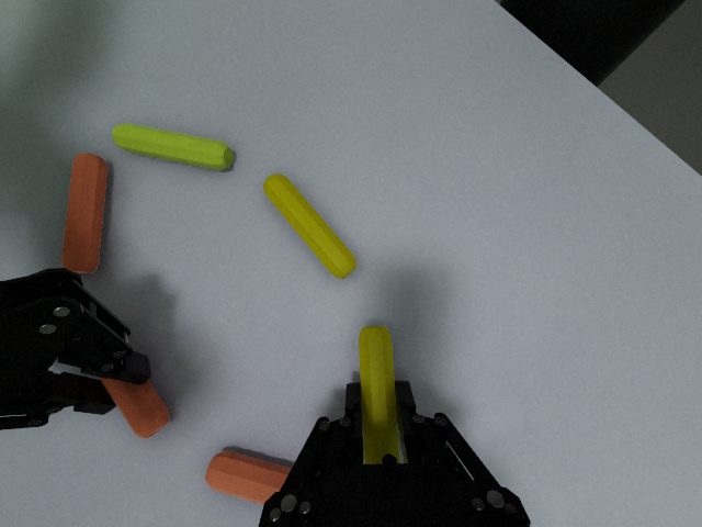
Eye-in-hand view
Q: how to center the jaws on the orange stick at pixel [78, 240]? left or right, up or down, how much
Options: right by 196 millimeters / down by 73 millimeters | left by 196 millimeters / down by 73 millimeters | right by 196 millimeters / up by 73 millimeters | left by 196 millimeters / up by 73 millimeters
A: left by 196 millimeters / up by 73 millimeters
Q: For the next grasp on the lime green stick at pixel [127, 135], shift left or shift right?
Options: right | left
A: left
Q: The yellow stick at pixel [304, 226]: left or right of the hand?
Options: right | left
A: left
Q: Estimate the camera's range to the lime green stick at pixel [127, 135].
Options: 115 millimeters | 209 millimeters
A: 209 millimeters
